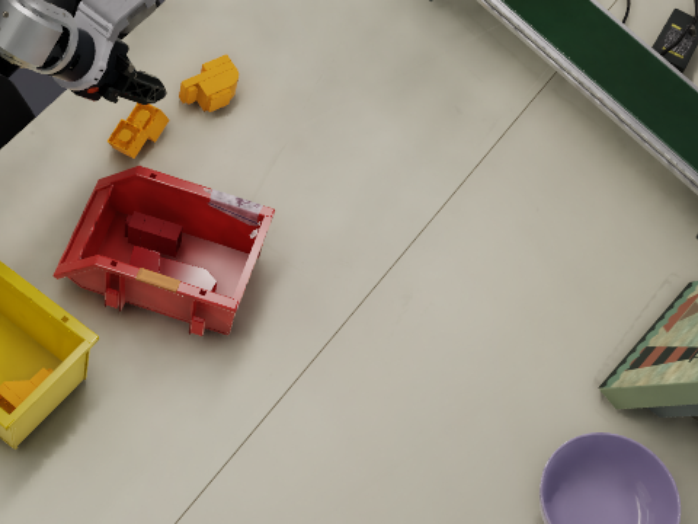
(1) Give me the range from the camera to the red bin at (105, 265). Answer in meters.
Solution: That's 1.40 m.
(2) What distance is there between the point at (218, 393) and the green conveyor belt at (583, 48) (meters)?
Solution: Close to 0.56 m.
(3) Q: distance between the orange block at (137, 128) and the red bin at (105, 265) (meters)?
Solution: I get 0.20 m.
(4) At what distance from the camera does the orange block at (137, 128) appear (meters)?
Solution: Its depth is about 1.54 m.
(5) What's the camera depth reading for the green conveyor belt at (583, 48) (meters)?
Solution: The green conveyor belt at (583, 48) sits about 1.64 m away.
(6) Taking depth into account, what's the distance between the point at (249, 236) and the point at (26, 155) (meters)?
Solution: My estimate is 0.25 m.
